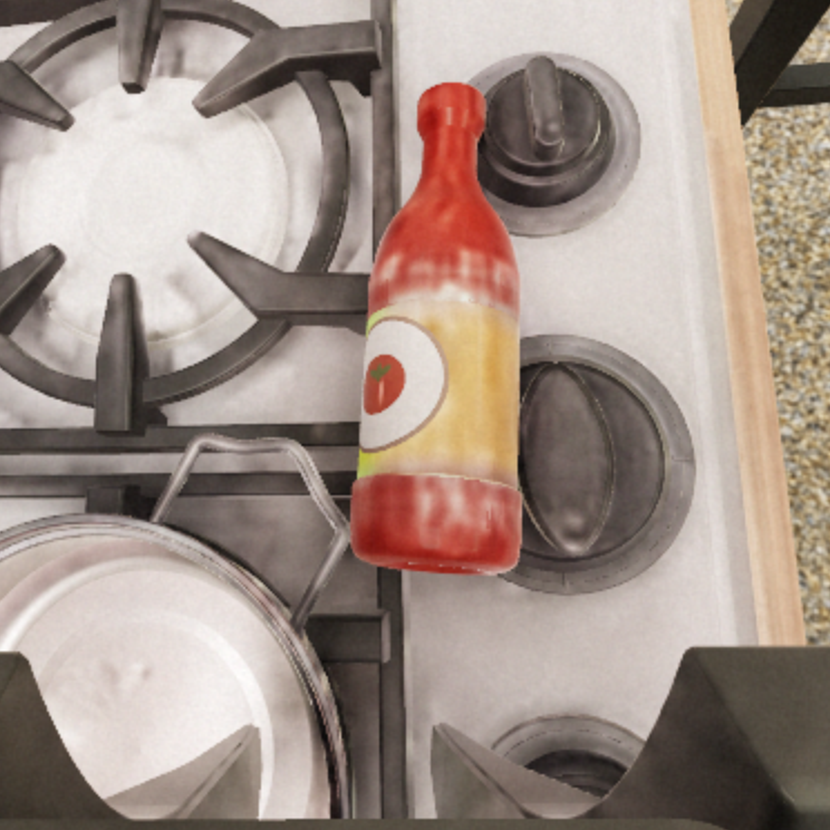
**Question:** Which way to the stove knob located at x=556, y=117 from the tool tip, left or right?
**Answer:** right

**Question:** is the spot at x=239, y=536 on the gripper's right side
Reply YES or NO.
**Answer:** NO

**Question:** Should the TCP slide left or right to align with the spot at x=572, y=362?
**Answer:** right

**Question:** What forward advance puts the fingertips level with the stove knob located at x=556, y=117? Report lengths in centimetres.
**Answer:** about 7.7 cm

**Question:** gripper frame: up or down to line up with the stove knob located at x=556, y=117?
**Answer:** up

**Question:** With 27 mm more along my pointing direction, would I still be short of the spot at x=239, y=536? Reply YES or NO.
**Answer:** YES

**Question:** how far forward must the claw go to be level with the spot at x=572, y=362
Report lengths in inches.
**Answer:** about 2.1 in

